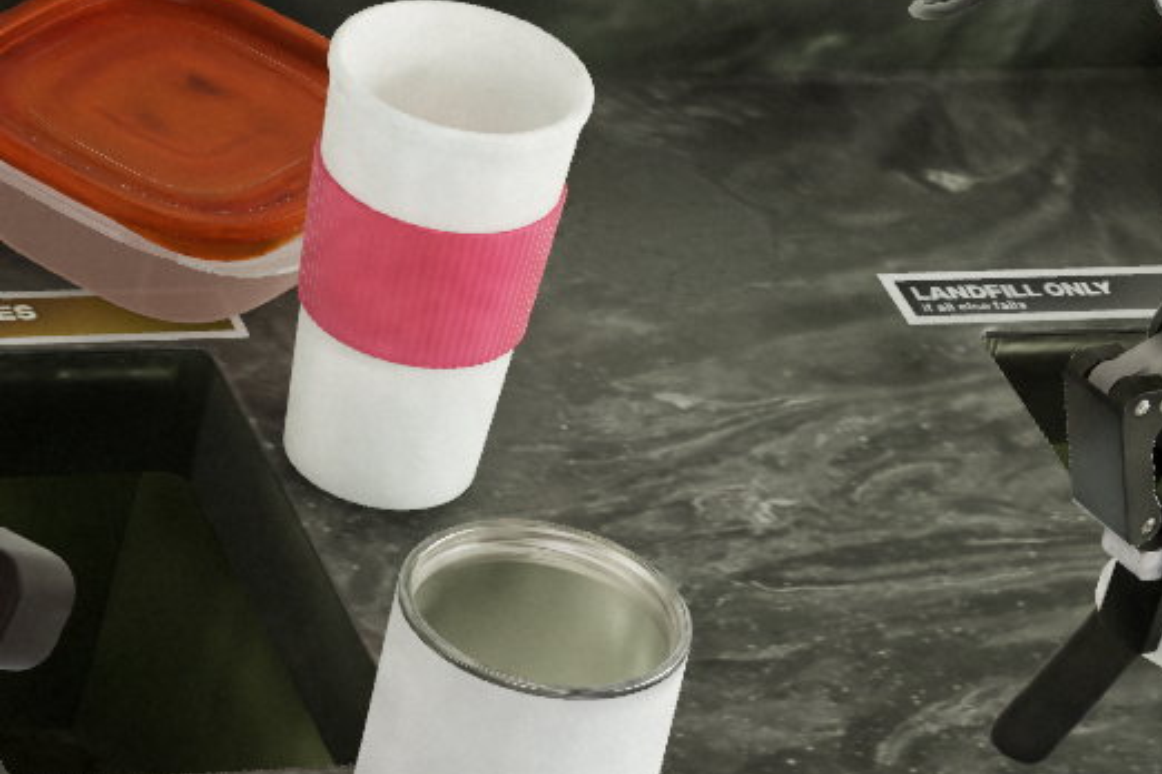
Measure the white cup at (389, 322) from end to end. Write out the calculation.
Actual size ≈ 17.6 cm
Edge pixels: (340, 497), (480, 6)
Apparent size = √((480 − 340)² + (497 − 6)²) = 511 px
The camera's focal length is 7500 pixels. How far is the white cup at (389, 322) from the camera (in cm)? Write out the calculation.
Depth = focal length × actual size / apparent size = 7500 × 17.6 / 511 = 258.3 cm
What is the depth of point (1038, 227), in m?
2.847
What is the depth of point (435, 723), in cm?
230.4
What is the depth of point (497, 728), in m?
2.295
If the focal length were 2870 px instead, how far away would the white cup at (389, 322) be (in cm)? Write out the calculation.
Depth = focal length × actual size / apparent size = 2870 × 17.6 / 511 = 98.8 cm
